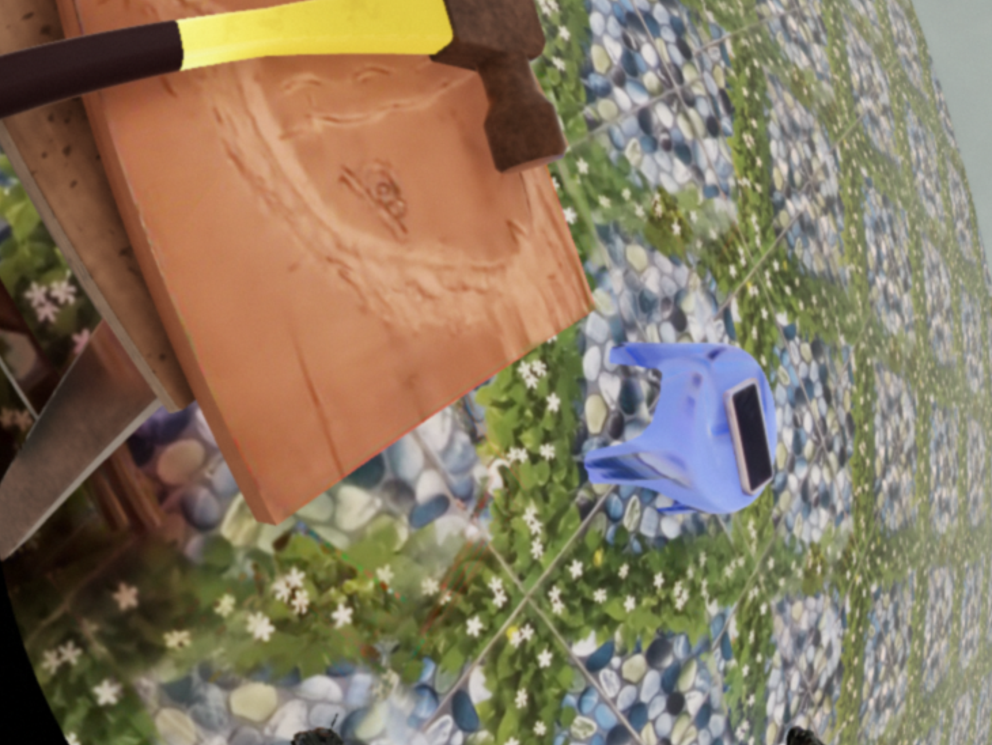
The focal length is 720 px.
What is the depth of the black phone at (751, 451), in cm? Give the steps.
Real size ≈ 14.3 cm
Endpoints: (738, 383), (760, 490)
Apparent size = √((760 − 738)² + (490 − 383)²) = 109 px
Distance from the camera = focal length × real size ÷ apparent size = 720 × 14.3 ÷ 109 = 94.5 cm
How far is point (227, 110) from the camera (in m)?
0.190
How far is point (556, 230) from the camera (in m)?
0.295
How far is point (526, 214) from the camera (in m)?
0.283
